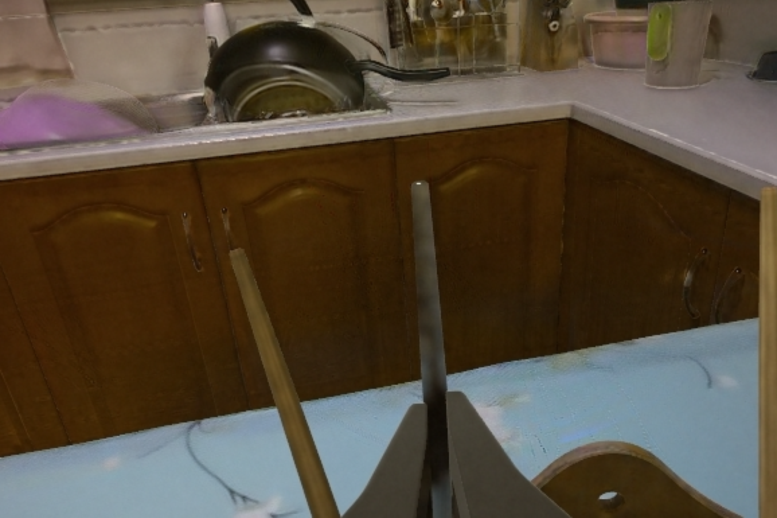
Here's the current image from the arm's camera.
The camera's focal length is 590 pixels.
Seen from the gripper's frame, the fingertips reach the bamboo chopstick @ <772, 425> by moving 8.3 centimeters to the right, 2.3 centimeters down and 2.3 centimeters forward.
